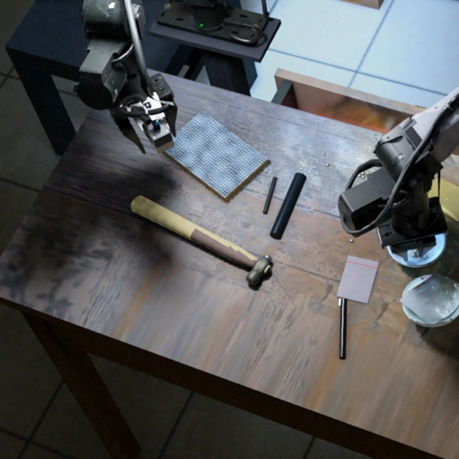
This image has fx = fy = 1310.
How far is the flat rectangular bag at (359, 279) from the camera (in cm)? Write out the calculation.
Physical size ≈ 5.0 cm
Edge pixels: (342, 275), (372, 283)
Size in pixels = √((372 − 342)² + (283 − 275)²) = 31 px
Depth = focal length × physical size ÷ size in pixels = 1310 × 5.0 ÷ 31 = 211.3 cm
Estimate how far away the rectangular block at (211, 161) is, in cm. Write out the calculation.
Physical size ≈ 10.4 cm
Edge pixels: (197, 180), (233, 133)
Size in pixels = √((233 − 197)² + (180 − 133)²) = 59 px
Depth = focal length × physical size ÷ size in pixels = 1310 × 10.4 ÷ 59 = 230.9 cm
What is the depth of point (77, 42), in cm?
287.7
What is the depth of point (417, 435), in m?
1.893
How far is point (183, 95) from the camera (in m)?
2.299
